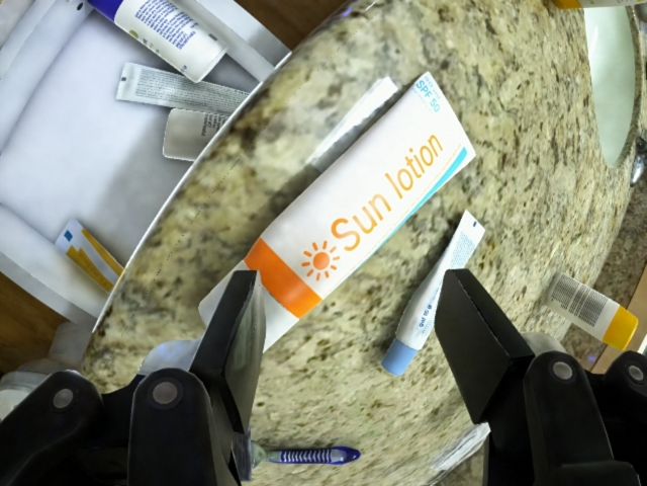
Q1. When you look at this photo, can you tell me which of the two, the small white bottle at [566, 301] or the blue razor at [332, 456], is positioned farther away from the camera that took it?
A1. The small white bottle

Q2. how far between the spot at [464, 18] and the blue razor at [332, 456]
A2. 31.9 centimeters

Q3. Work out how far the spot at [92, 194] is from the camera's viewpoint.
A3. 19.5 centimeters

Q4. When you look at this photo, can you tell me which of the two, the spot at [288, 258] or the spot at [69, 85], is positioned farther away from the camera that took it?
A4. The spot at [69, 85]

